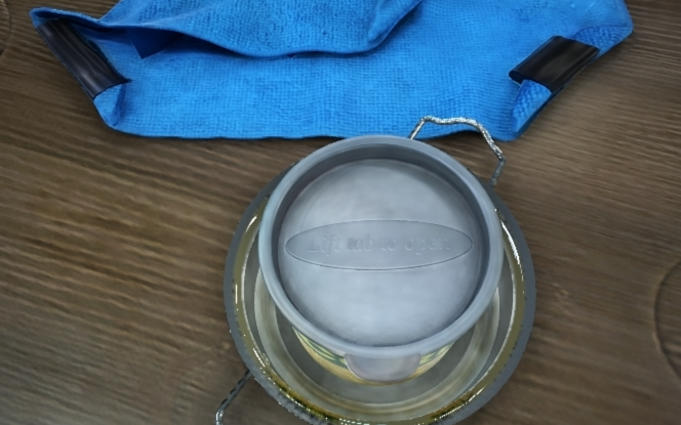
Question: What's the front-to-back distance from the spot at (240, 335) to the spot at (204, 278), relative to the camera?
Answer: 1.6 inches.

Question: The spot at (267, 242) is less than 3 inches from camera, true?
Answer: Nope.

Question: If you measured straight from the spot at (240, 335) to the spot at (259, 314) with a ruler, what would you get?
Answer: 1.2 inches.

